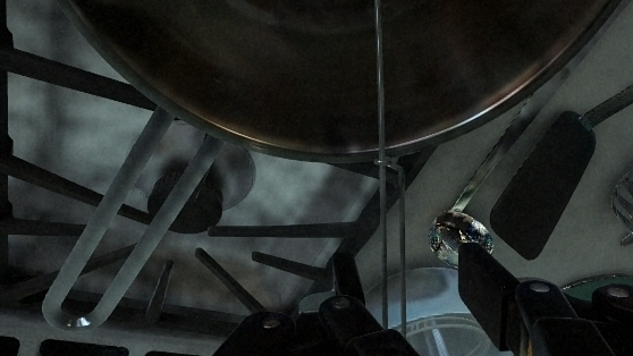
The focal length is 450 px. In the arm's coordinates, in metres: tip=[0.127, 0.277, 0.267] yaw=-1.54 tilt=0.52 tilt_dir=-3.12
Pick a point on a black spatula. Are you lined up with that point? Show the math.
Black spatula: pixel (573, 135)
Going straight down, the gripper lands at: (347, 29)
Error right in the image ≈ 0.180 m
Error up in the image ≈ -0.077 m
Image right, in the arm's axes = (cos(yaw), sin(yaw)) = (cos(-1.54), sin(-1.54)) = (0.031, -1.000)
Image up, in the arm's axes = (-sin(yaw), cos(yaw)) = (1.000, 0.031)
Move = error right × image right + error up × image up = 0.180 × (0.031, -1.000) + (-0.077) × (1.000, 0.031) = (-0.071, -0.182) m
New position = tip + move = (0.127, 0.277) + (-0.071, -0.182) = (0.056, 0.095) m
Distance to move = √((-0.071)² + (-0.182)²) = 0.195 m
Lined up (within 0.02 m)? 0.195 ≥ 0.02, so no
